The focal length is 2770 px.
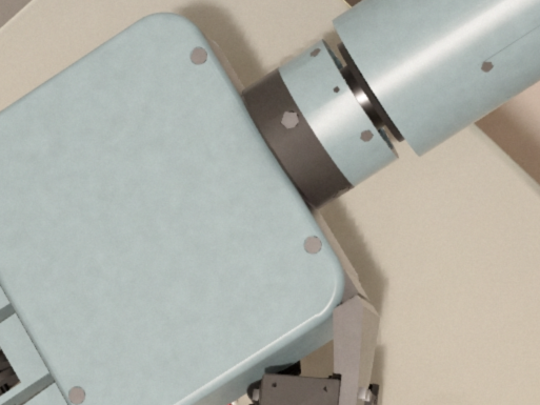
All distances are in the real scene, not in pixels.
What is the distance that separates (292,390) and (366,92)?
89mm

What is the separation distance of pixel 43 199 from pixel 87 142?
0.02 meters

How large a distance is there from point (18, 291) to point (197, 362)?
2.33 inches

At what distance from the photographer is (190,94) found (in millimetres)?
815

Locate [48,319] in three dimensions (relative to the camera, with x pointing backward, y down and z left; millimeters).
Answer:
(-813, 34, 65)

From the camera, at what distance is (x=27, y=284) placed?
81.6cm

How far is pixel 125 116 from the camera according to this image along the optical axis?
0.82 m

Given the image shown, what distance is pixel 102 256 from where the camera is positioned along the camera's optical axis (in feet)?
2.66

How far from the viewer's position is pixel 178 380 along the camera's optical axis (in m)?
0.80

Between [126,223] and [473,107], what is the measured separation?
10.6cm

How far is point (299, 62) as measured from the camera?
0.81m

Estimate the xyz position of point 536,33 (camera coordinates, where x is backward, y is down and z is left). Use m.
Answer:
(-0.792, -0.048, -0.076)

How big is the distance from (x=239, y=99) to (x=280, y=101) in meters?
0.01

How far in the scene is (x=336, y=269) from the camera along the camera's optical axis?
2.609ft

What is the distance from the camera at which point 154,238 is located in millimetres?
809

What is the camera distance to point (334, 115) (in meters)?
0.80

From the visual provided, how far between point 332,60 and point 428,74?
0.096 feet

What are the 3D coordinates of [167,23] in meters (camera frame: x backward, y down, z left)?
(-0.820, -0.053, 0.030)
